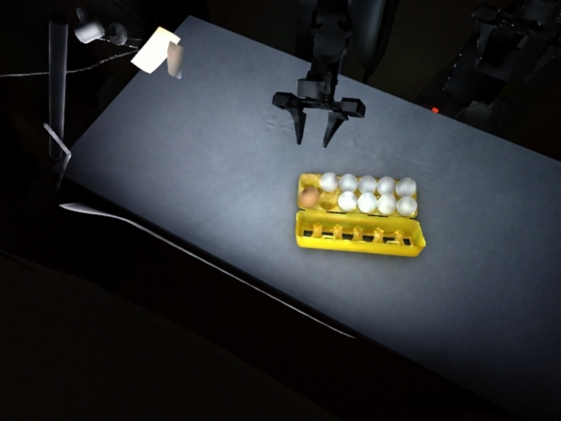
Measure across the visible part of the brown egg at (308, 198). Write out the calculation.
True span ≈ 4.8 cm
Edge pixels: (302, 204), (317, 190)
Span in the image = √((317 - 302)² + (204 - 190)²) = 21 px
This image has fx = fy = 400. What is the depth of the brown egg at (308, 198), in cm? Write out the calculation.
Distance = focal length × true span / span in the image = 400 × 4.8 / 21 = 91.4 cm
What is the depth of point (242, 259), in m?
0.871
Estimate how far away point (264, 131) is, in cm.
101.2
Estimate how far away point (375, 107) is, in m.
1.043
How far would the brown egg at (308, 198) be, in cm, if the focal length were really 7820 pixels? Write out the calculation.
Distance = focal length × true span / span in the image = 7820 × 4.8 / 21 = 1787.4 cm
